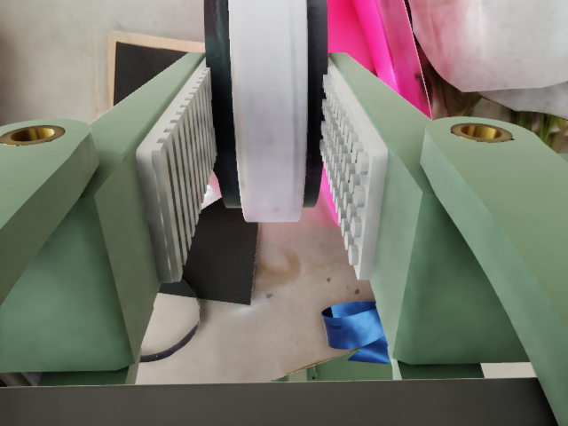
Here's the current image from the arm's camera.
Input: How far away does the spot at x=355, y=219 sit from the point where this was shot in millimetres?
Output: 63 millimetres.
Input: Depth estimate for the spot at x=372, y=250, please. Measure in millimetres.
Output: 63 millimetres.
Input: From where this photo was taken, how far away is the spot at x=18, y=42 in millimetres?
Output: 293 millimetres.
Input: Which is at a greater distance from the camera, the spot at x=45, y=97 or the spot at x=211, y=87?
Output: The spot at x=45, y=97.
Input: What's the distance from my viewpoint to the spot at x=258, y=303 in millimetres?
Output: 328 millimetres.
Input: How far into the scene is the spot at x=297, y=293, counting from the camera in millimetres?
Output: 326 millimetres.
